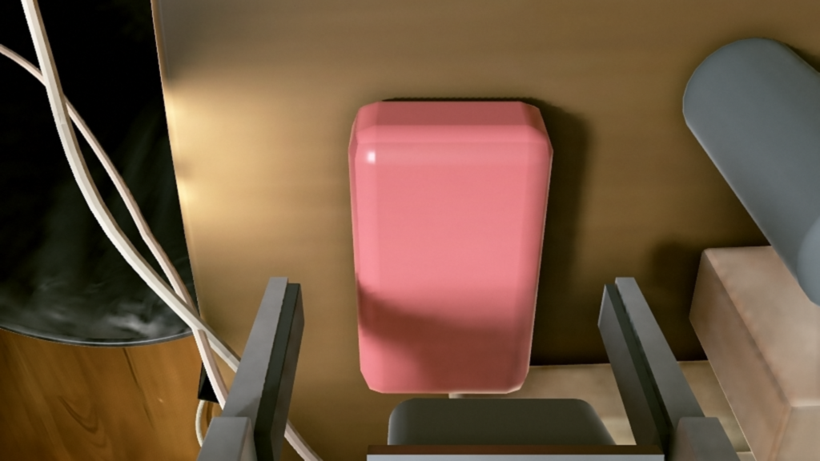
Q: Could you estimate how far the white charging cable at (188,314) is from the camera?
A: The depth of the white charging cable at (188,314) is 8.2 inches.
Q: Are my finger tips less than 1.3 inches off from the spot at pixel (217,145)?
A: no
Q: Looking at the image, is the white charging cable at (188,314) situated on the gripper's left or right?
A: Horizontally, the white charging cable at (188,314) is offset from the gripper to the left.
Q: You're trying to reach the spot at pixel (544,50). Move left or right?
A: The lateral correction needed for the spot at pixel (544,50) is to the right.
Q: Does the spot at pixel (256,94) lie left or right of the jaws?
A: To reach the spot at pixel (256,94), the hand has to go left.
